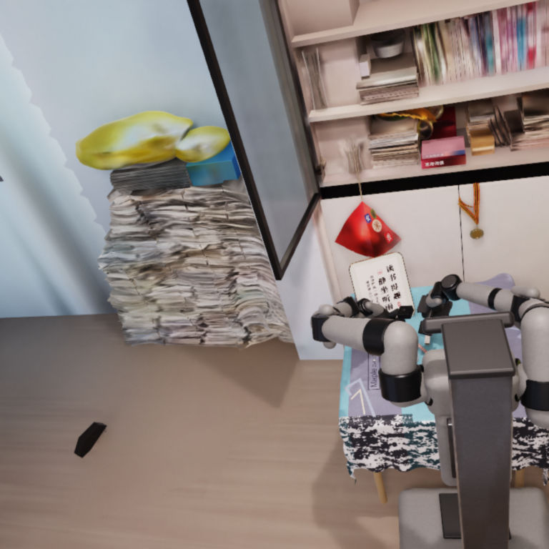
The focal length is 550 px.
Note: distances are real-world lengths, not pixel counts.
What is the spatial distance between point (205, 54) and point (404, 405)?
971 millimetres

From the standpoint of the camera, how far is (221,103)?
145.2 centimetres

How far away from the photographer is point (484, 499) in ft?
3.906

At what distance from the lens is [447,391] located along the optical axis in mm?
1197

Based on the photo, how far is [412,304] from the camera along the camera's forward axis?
2003 millimetres

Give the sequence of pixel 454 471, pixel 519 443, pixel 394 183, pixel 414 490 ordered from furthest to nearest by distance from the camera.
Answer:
pixel 394 183 > pixel 414 490 > pixel 519 443 > pixel 454 471

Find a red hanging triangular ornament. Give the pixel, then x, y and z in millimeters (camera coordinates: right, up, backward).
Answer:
[377,239], at (404, 136, -2162)

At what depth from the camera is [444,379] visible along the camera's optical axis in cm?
119.5

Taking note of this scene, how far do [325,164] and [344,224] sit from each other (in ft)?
0.842

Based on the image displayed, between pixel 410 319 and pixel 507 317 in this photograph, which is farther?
pixel 410 319

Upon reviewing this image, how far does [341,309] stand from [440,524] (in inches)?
31.32

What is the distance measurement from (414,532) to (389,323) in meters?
0.919

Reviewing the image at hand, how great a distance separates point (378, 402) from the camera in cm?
176.1

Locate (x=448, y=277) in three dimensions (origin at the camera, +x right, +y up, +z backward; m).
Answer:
(0.527, -0.008, -1.674)

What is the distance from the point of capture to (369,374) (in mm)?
1857

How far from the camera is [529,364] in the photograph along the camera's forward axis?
1.166 m

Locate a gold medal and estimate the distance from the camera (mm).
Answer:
(477, 204), 2043 mm

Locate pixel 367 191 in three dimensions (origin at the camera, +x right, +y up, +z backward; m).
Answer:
(0.361, 0.322, -2.138)

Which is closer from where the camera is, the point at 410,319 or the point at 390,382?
the point at 390,382
